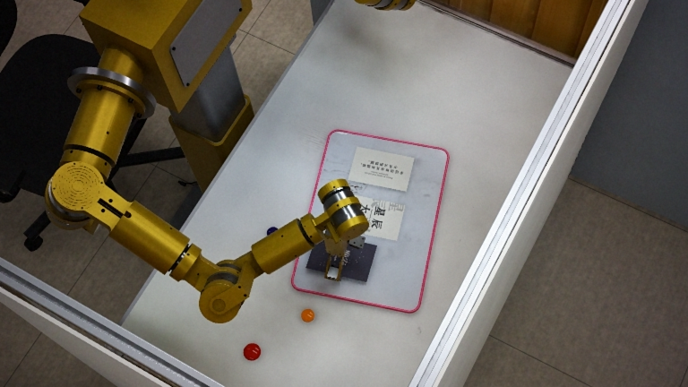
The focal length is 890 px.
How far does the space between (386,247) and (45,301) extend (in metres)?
0.941

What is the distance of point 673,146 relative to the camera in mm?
2474

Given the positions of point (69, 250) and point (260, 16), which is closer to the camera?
point (69, 250)

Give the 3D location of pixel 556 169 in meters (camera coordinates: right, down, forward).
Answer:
(0.469, -0.052, 1.972)

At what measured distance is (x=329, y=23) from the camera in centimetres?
233.1

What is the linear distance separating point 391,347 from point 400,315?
7.5cm

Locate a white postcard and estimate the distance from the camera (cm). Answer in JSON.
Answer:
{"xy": [368, 159], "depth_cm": 215.8}

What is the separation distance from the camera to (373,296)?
6.630ft

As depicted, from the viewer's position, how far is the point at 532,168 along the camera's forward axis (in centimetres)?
134.9

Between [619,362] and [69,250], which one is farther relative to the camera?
[69,250]

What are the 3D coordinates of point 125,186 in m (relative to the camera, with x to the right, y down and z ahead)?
(-0.733, -0.023, 3.001)

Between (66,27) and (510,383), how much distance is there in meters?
2.009

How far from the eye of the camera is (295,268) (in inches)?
80.90

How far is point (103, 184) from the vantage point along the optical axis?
1.638 m

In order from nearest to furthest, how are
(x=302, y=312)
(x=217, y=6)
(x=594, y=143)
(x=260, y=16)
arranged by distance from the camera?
(x=217, y=6) < (x=302, y=312) < (x=594, y=143) < (x=260, y=16)

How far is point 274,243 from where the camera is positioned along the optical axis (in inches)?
66.58

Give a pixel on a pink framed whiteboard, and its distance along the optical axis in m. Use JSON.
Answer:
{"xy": [402, 276], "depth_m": 2.037}

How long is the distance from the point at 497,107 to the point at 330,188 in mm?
692

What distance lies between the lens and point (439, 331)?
4.087ft
